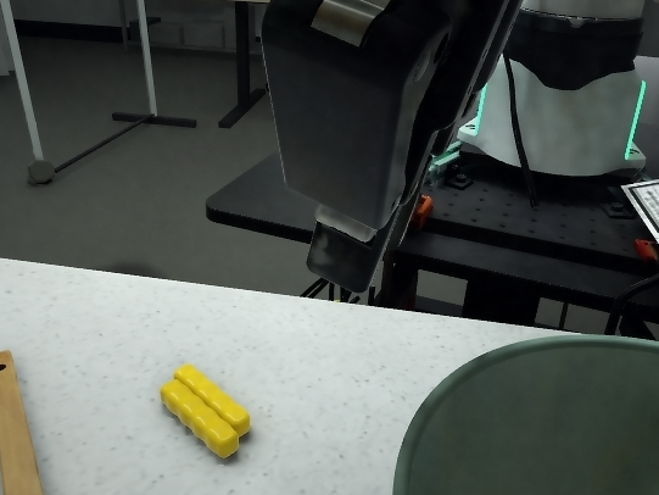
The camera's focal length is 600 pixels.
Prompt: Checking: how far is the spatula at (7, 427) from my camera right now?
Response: 278 mm

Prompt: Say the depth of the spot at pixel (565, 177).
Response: 592 mm

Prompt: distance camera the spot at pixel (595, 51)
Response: 524 mm

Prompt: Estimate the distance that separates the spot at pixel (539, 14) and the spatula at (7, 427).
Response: 512 mm

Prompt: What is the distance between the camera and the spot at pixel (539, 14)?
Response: 533 mm

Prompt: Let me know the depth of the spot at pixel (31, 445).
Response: 270 mm

